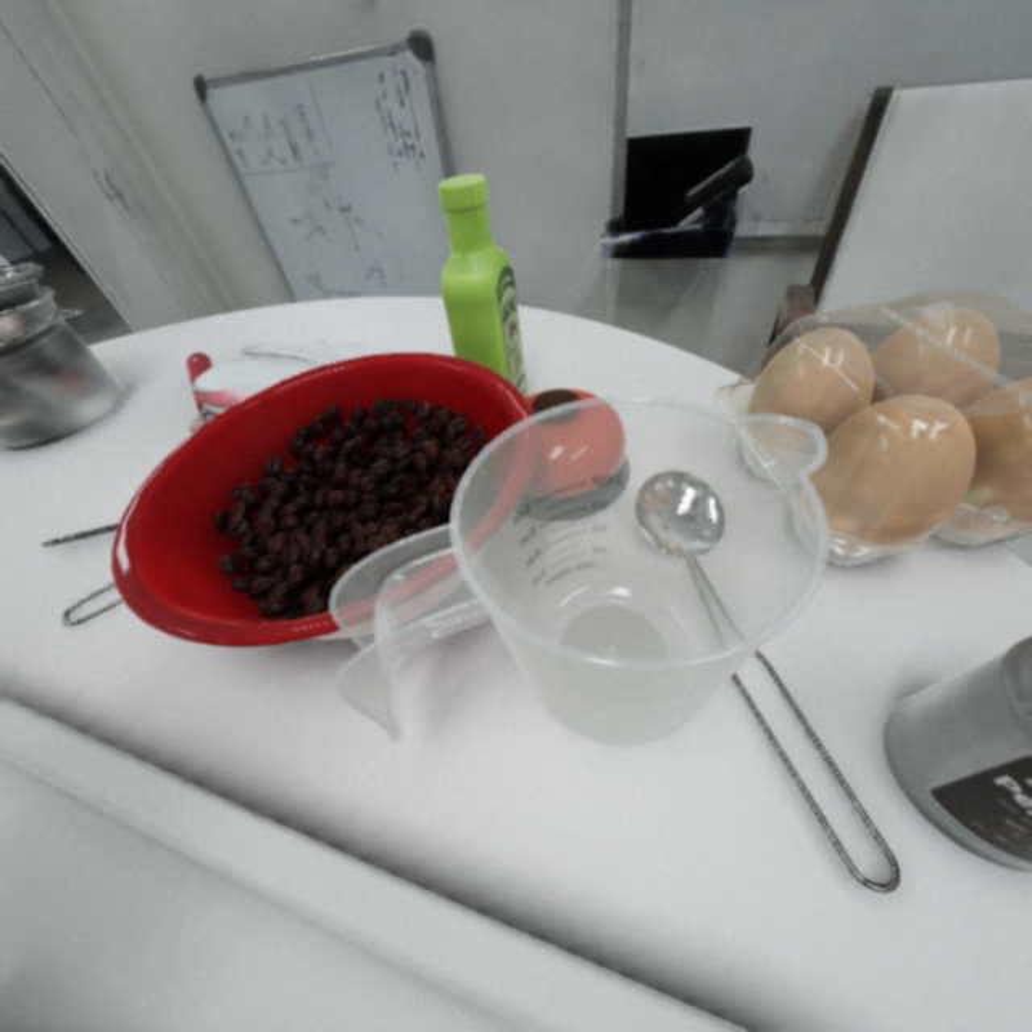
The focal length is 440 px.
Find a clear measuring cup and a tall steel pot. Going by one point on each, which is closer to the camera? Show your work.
Clear measuring cup: at (561, 508), depth ≈ 15.5 cm
Tall steel pot: at (36, 405), depth ≈ 30.1 cm
Depths: 15.5 < 30.1
Closer to the camera: clear measuring cup
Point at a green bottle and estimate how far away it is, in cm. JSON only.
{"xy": [465, 203], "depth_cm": 19.3}
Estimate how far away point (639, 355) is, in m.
0.303
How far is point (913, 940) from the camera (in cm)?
10.8
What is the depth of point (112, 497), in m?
0.269
